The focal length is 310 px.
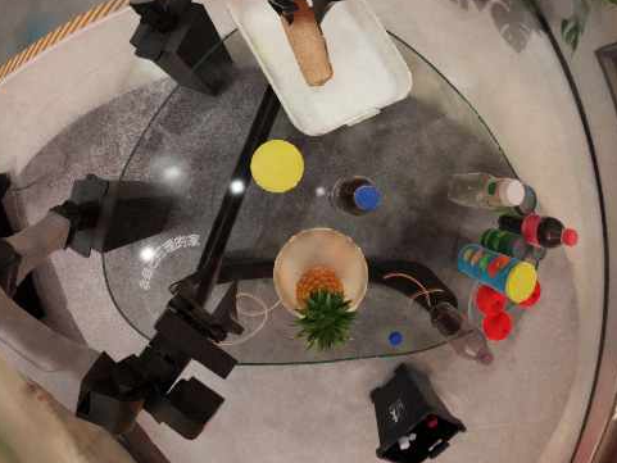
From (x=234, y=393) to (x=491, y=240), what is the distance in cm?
104.6

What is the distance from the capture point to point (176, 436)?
3.600 ft

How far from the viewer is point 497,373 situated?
1134 mm

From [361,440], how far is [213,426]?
0.66m

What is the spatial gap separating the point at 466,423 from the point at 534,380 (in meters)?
0.43

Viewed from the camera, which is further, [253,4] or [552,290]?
[552,290]

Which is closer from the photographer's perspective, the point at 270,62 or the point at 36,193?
the point at 270,62

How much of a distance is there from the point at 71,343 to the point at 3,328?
0.08 metres

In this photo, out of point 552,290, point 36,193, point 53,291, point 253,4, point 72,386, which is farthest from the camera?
point 552,290

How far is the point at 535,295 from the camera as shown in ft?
1.90

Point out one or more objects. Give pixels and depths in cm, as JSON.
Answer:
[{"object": "black trash bin", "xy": [411, 436], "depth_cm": 79.2}, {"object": "dark drink bottle", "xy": [541, 228], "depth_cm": 46.7}, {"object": "clear bottle", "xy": [463, 344], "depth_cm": 48.1}, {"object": "blue canister", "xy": [475, 262], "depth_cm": 55.8}]

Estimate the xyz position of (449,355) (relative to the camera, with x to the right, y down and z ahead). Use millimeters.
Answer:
(591, 501, 1098)

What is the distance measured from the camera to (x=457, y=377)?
3.667 ft

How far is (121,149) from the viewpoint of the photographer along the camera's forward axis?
0.92 m

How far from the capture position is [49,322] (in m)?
0.99

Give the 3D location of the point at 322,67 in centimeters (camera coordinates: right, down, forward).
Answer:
(2.9, -27.2, 45.9)

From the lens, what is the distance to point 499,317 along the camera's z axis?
59.5 centimetres

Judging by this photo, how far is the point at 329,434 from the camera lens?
1123 millimetres
